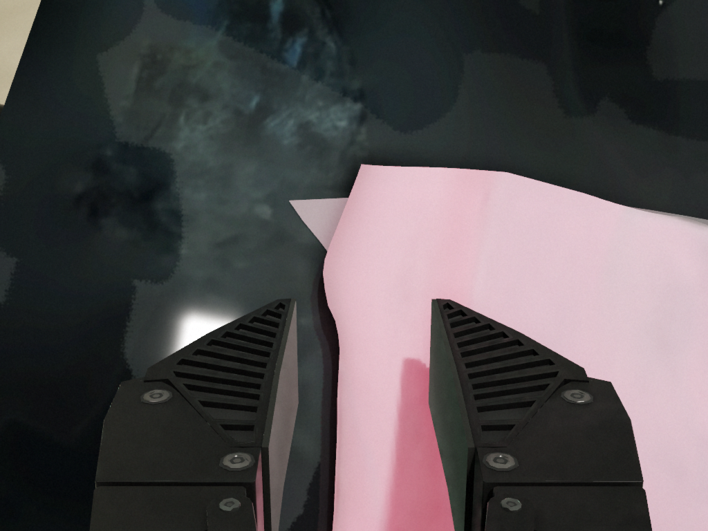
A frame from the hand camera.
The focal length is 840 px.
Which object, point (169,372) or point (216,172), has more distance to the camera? Point (216,172)
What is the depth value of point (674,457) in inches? Roughly 9.7 inches
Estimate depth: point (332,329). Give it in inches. Roughly 9.6 inches
